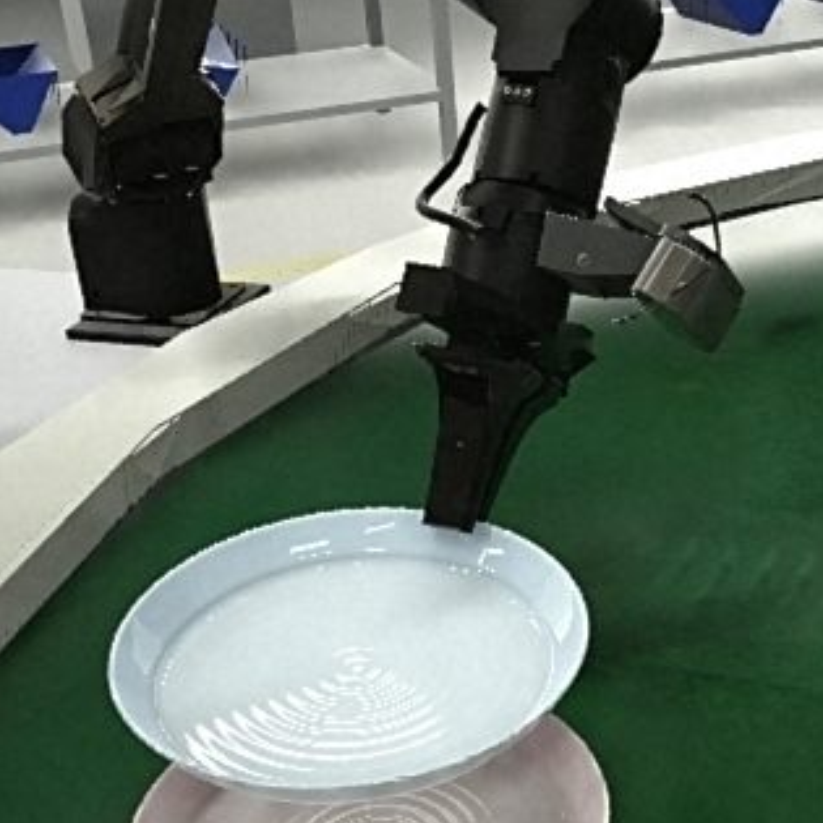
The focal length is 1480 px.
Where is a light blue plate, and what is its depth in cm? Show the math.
Pixel: (278, 623)
Opposite edges: (110, 657), (585, 657)
Size in the image = 585 - 110 = 475 px
Actual size ≈ 17.8 cm
Depth = focal length * actual size / size in the image = 1480 * 17.8 / 475 = 55.5 cm
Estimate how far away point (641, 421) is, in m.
0.886
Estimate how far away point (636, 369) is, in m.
0.952
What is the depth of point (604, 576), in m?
0.737
